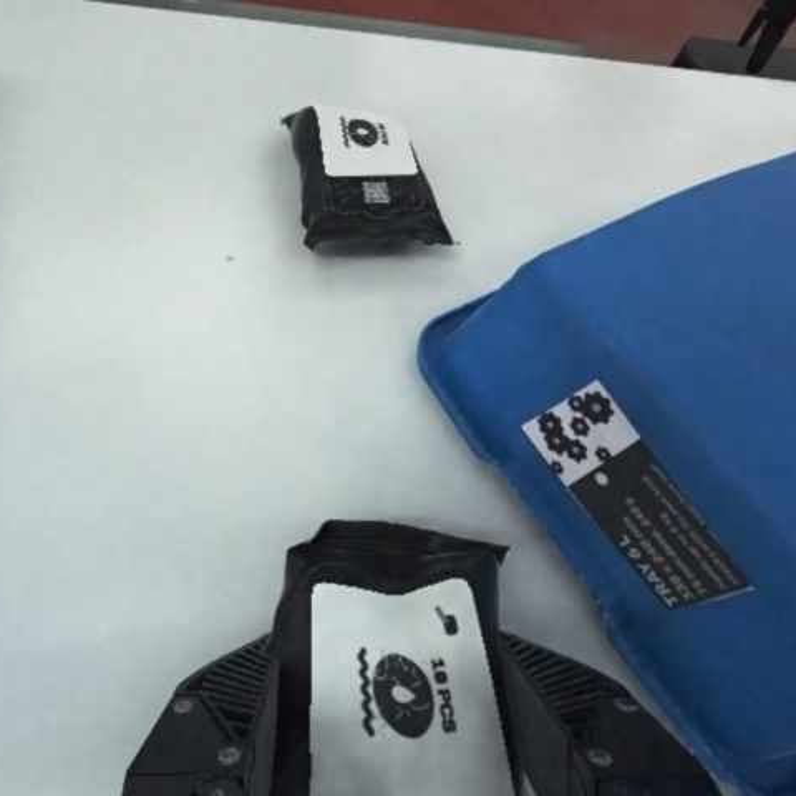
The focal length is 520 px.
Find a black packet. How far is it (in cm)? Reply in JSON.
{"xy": [359, 198], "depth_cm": 28.8}
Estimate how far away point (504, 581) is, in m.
0.22
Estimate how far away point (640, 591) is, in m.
0.20
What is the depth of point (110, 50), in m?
0.38
